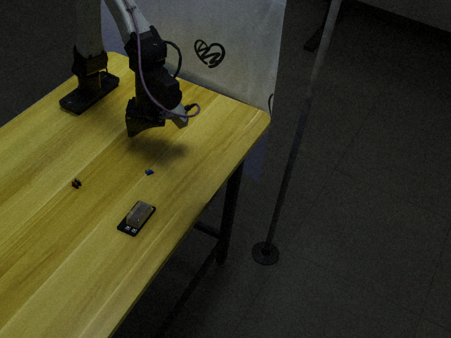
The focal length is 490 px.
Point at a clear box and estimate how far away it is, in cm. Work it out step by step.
Position in the image: (140, 209)
Endpoints: (130, 225), (148, 202)
Apparent span = sqrt((148 - 130)^2 + (225 - 202)^2) = 29 px
True span ≈ 7.0 cm
Distance = focal length * true span / apparent span = 490 * 7.0 / 29 = 118.3 cm
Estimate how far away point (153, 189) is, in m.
1.244
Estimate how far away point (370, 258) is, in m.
2.122
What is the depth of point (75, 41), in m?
2.977
